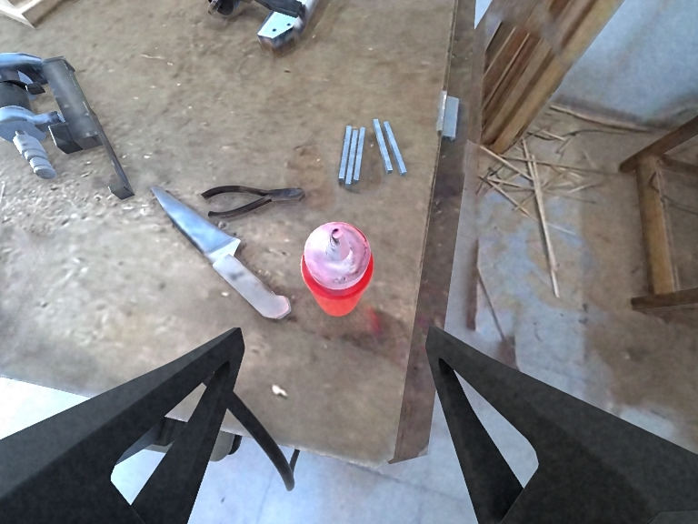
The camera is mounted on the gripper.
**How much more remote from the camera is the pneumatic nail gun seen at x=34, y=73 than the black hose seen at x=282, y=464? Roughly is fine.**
About 14 cm

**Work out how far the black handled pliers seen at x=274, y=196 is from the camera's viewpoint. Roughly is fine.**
About 36 cm

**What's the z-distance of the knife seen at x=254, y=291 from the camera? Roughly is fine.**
About 31 cm

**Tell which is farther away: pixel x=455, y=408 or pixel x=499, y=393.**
Pixel x=455, y=408

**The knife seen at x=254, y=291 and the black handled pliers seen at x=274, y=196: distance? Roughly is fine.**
About 15 cm

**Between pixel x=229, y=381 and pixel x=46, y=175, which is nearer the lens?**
Pixel x=229, y=381

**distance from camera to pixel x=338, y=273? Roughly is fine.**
About 15 cm

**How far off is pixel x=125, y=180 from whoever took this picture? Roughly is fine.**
About 36 cm

